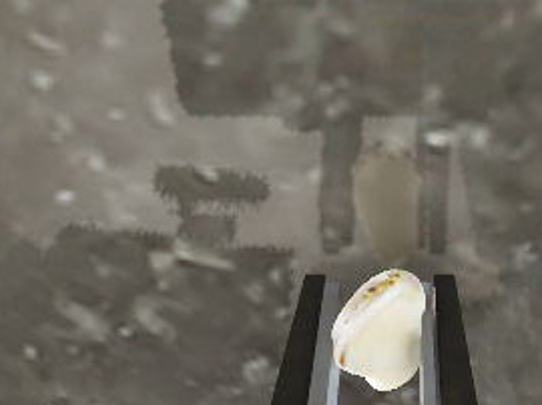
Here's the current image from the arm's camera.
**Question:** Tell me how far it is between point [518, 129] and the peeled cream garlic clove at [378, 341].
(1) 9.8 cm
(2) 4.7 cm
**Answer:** 2

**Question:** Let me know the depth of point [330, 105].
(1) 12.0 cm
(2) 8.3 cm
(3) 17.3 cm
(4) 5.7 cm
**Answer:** 1

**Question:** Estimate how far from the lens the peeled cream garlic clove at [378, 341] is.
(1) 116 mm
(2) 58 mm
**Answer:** 1

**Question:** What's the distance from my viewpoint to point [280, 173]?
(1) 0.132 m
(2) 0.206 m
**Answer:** 1

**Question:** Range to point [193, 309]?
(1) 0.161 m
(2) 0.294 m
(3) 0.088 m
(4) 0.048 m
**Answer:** 1

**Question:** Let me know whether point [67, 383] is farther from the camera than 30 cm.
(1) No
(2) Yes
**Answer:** 1

